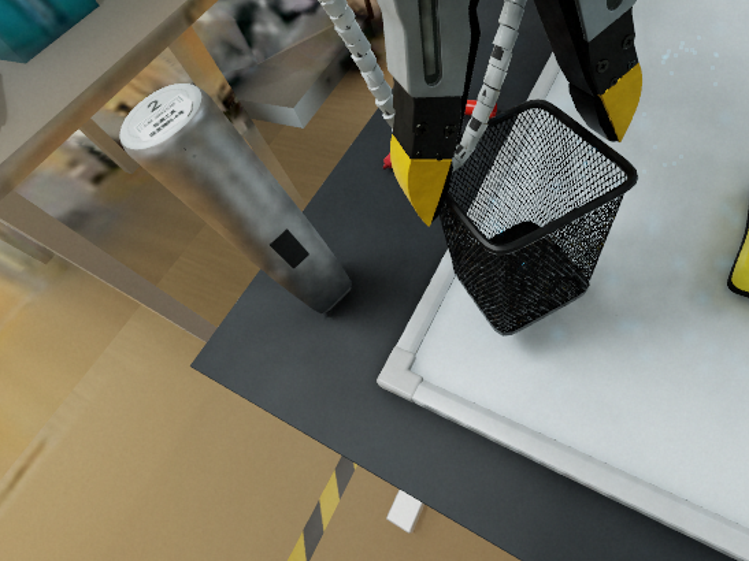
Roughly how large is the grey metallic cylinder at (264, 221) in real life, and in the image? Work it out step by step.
Real size ≈ 19.8 cm
Edge pixels: (143, 100), (342, 298)
Apparent size = √((342 − 143)² + (298 − 100)²) = 281 px
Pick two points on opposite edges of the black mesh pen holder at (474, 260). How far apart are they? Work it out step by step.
Real size ≈ 12.1 cm
Edge pixels: (473, 301), (588, 130)
Apparent size = √((588 − 473)² + (301 − 130)²) = 206 px
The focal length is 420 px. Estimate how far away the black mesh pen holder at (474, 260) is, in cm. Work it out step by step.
Distance = focal length × real size / apparent size = 420 × 12.1 / 206 = 24.7 cm
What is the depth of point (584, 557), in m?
0.248
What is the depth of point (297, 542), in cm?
94.8
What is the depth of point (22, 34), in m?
0.791
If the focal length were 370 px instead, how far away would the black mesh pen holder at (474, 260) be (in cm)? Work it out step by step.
Distance = focal length × real size / apparent size = 370 × 12.1 / 206 = 21.7 cm
